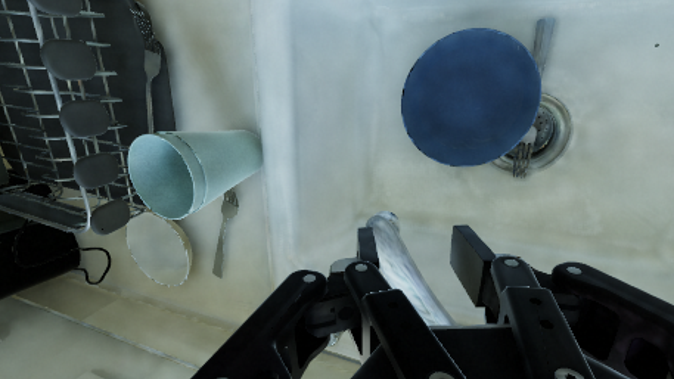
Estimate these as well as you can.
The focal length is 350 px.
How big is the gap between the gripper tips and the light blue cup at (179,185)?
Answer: 333 millimetres
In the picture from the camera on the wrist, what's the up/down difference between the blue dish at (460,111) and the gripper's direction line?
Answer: 32 millimetres up
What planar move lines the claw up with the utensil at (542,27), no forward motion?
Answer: 223 millimetres right, 135 millimetres up
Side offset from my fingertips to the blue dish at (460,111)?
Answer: 139 millimetres right
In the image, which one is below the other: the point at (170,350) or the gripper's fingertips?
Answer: the point at (170,350)
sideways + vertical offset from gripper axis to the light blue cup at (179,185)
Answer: 224 millimetres left, 40 millimetres down
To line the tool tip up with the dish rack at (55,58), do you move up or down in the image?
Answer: up
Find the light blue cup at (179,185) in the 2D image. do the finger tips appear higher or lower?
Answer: lower
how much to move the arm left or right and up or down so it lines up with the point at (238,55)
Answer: 158 millimetres left, 101 millimetres up
